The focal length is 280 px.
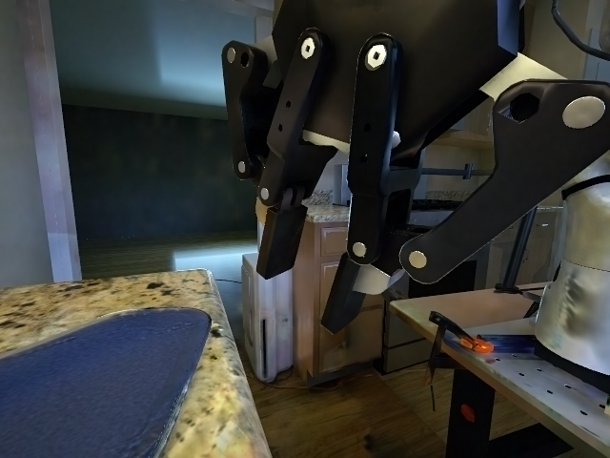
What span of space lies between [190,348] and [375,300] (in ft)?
4.343

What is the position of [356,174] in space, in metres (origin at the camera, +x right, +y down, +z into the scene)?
(0.016, -0.017, 0.085)

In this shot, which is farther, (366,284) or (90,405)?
(90,405)

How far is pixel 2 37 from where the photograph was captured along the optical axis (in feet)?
3.513

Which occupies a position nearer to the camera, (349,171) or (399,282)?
(349,171)

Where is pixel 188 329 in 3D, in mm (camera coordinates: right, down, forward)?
(-101, 87, 238)

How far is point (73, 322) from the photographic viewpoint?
25.7cm

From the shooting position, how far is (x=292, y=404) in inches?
52.33

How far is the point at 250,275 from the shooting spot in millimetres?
1494

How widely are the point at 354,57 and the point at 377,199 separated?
45 mm

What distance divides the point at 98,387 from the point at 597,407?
0.580 metres

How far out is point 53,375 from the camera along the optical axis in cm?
17.8

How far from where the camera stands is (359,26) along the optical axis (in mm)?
83

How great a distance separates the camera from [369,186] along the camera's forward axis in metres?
0.084

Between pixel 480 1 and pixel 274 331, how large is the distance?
1.521 meters

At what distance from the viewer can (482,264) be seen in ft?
5.533

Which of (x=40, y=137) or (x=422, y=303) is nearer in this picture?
(x=422, y=303)
